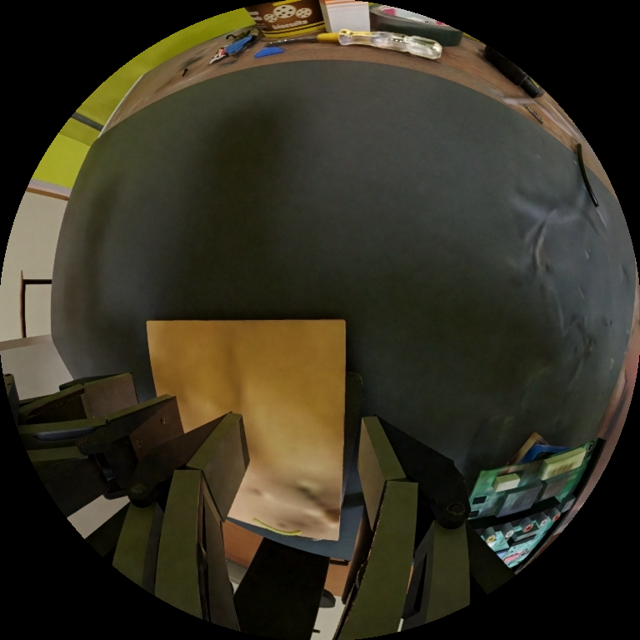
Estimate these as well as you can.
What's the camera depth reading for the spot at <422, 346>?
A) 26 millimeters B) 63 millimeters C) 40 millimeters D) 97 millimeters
D
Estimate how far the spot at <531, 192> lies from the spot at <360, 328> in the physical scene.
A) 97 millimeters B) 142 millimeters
B
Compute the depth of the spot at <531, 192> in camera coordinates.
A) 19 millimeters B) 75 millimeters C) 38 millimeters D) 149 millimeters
B
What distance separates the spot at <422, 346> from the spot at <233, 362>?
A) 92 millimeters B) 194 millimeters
A
